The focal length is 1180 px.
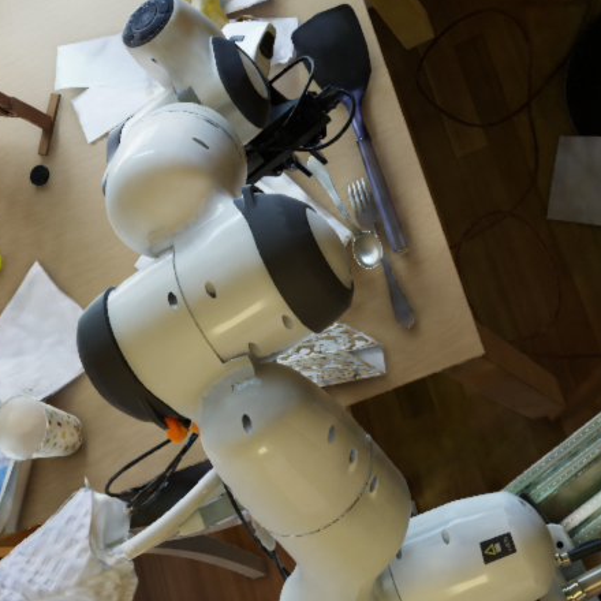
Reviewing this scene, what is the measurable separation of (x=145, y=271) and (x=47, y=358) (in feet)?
2.735

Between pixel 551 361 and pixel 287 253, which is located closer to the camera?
pixel 287 253

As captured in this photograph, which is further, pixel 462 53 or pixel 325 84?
pixel 462 53

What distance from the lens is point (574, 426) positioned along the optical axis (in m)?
2.111

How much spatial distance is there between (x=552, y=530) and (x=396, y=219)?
17.10 inches

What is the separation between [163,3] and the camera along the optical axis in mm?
1213

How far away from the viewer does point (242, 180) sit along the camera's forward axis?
0.975 m

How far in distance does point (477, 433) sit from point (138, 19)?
3.932ft

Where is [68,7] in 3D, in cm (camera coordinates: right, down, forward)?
(-34.8, -44.1, 179.1)

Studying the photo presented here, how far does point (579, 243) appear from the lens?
2.172 metres

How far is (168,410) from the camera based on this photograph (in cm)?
87.5

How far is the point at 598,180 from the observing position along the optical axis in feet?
7.080

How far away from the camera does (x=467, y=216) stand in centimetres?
226.6

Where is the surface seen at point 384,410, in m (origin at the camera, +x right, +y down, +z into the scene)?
(0.161, 0.211, 2.256)

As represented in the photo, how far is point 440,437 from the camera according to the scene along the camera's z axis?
2203 millimetres

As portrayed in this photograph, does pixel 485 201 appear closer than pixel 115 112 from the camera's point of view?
No

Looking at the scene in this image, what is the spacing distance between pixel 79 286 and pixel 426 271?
20.28 inches

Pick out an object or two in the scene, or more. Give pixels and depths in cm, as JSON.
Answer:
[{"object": "patterned paper cup", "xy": [32, 425], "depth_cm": 162.8}, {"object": "spatula", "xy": [321, 43], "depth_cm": 157.2}, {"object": "rectangular sheet", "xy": [577, 189], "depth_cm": 217.7}, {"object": "metal spoon", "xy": [369, 242], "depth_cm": 142.7}, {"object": "silver utensil", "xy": [406, 321], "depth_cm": 148.2}, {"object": "white napkin", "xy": [47, 362], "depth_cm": 167.0}]
